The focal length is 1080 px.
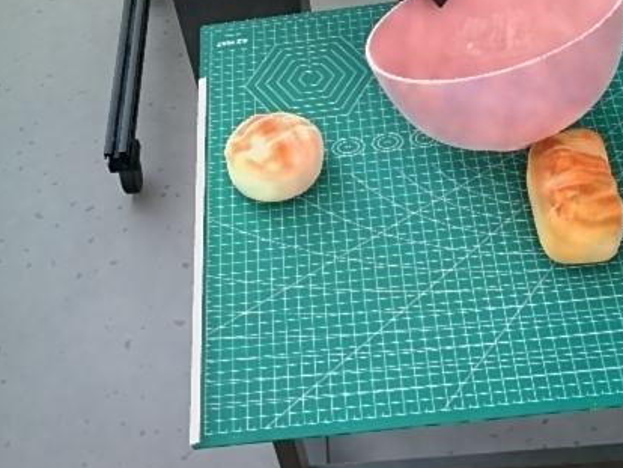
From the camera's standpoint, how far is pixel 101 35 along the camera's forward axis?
87.14 inches

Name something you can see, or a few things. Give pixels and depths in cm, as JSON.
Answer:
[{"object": "pink bowl", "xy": [548, 20], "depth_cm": 90.9}, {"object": "light brown bread", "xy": [258, 161], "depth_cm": 85.2}]

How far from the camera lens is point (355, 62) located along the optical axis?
3.193 feet

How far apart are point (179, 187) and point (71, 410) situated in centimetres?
46.5

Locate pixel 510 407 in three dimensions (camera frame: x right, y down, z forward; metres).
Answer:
(0.136, 0.118, 0.733)

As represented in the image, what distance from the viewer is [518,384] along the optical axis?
74.4cm

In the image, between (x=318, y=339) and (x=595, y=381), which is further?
(x=318, y=339)

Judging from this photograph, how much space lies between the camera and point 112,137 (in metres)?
1.829

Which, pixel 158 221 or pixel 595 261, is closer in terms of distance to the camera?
pixel 595 261

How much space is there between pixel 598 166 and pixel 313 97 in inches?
10.44

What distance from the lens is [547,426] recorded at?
1529 mm

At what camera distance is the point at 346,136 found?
0.916 metres

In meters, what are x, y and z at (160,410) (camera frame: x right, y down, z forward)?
(-0.229, 0.267, 1.626)

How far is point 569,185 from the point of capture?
0.789m

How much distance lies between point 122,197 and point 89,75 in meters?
0.345

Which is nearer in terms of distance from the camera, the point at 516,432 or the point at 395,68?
the point at 395,68

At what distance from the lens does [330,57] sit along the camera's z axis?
981mm

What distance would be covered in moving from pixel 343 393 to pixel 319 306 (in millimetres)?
79
